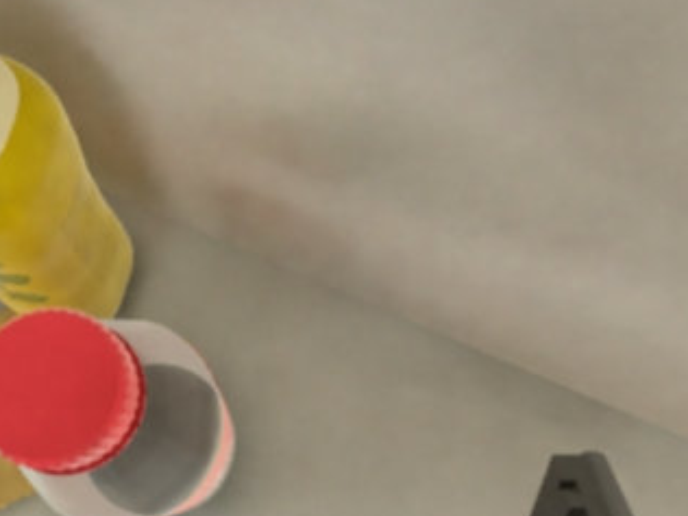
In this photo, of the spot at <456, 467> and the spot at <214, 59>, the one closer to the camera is the spot at <214, 59>.
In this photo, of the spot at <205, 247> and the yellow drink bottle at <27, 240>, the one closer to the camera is the yellow drink bottle at <27, 240>.
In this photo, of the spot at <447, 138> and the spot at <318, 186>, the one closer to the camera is the spot at <447, 138>.
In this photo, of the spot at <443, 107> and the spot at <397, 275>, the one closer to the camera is the spot at <443, 107>.
